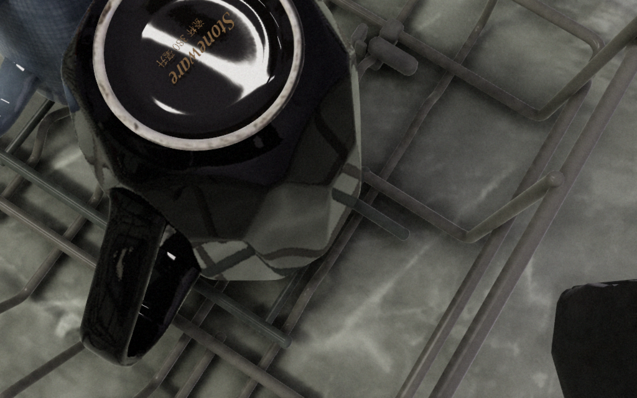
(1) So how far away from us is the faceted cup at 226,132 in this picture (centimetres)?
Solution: 16.2 centimeters
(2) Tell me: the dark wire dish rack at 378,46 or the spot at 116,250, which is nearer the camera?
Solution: the spot at 116,250
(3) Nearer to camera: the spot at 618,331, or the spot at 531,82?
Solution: the spot at 618,331
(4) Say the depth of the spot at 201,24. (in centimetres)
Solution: 17.1 centimeters
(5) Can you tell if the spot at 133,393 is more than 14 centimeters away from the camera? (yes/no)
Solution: yes
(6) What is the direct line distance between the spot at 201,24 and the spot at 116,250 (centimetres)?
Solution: 6.3 centimeters
